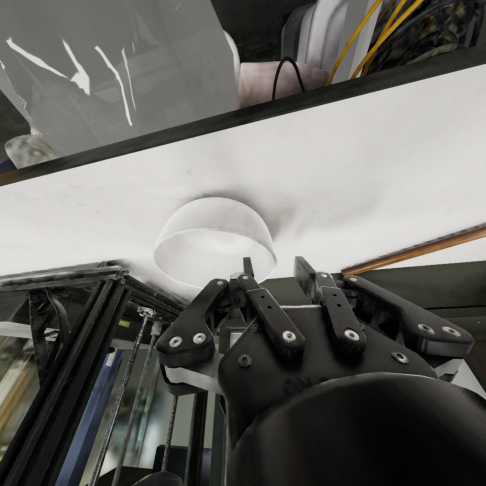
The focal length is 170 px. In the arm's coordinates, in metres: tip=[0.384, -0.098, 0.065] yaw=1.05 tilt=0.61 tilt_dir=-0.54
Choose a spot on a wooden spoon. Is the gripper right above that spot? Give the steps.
Wooden spoon: at (443, 244)
Where the gripper would land: (269, 245)
Offset right in the picture: about 0.213 m
Offset up in the picture: about -0.012 m
Picture right, in the arm's axes = (cos(yaw), sin(yaw)) = (cos(1.05), sin(1.05)) = (0.498, 0.867)
Picture up, in the arm's axes = (-sin(yaw), cos(yaw)) = (-0.867, 0.498)
Move = offset right * picture right + offset up * picture up = 0.213 * (0.498, 0.867) + (-0.012) * (-0.867, 0.498) = (0.116, 0.179) m
New position = tip + move = (0.384, -0.098) + (0.116, 0.179) = (0.500, 0.081) m
Length of the move = sqrt(0.116^2 + 0.179^2) = 0.213 m
Lined up (within 0.02 m)? 0.213 >= 0.02, so no
